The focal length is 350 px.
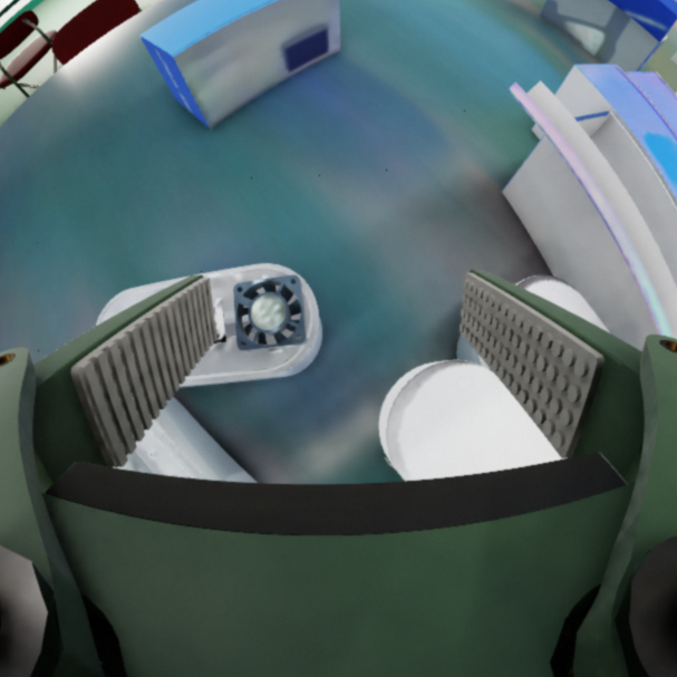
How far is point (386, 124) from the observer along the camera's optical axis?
28.1 cm

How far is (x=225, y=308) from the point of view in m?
0.198

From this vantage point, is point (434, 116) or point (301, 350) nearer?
point (301, 350)

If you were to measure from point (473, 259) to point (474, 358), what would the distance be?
0.091 meters

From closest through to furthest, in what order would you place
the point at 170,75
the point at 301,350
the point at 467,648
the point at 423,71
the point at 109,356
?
the point at 467,648
the point at 109,356
the point at 301,350
the point at 170,75
the point at 423,71

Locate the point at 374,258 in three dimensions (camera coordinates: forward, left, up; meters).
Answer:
(0.263, -0.028, 0.062)

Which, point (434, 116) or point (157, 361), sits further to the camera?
point (434, 116)

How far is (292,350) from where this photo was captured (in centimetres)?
19.4

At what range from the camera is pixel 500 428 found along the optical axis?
0.159 m

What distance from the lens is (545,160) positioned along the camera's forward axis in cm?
19.6

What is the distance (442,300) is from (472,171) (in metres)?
0.130

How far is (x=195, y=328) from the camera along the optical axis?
98mm

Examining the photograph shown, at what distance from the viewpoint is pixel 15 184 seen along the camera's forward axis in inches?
11.61

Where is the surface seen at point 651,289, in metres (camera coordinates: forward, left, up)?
(0.104, -0.134, 0.021)

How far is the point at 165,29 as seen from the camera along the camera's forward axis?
0.193 meters

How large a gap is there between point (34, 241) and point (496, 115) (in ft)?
1.734

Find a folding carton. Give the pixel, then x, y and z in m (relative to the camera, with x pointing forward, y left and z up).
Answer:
[229,39], at (0.205, 0.094, 0.251)

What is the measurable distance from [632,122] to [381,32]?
301 millimetres
